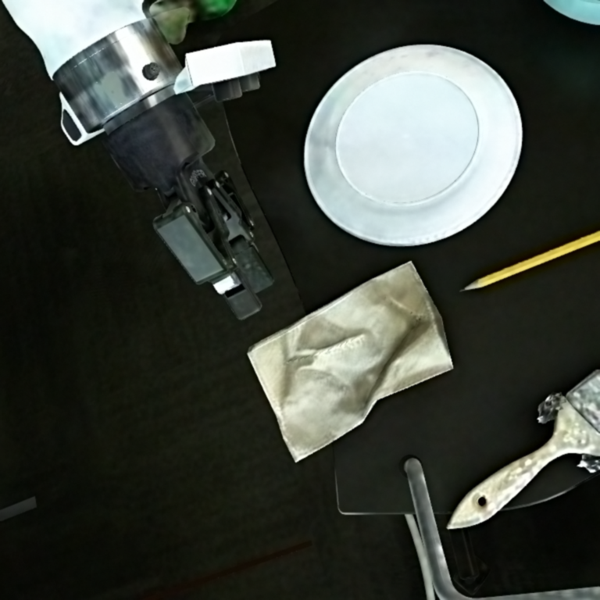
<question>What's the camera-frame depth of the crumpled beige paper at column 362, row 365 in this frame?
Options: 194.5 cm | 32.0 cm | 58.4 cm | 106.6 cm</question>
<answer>58.4 cm</answer>
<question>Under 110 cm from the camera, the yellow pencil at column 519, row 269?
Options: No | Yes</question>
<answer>Yes</answer>
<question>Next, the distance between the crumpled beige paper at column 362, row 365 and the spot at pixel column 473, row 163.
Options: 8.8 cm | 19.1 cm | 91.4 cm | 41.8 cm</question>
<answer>19.1 cm</answer>
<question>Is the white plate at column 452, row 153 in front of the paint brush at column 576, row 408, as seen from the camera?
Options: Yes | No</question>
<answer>No</answer>
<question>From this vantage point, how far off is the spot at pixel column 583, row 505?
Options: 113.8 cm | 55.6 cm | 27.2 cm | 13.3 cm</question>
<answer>113.8 cm</answer>
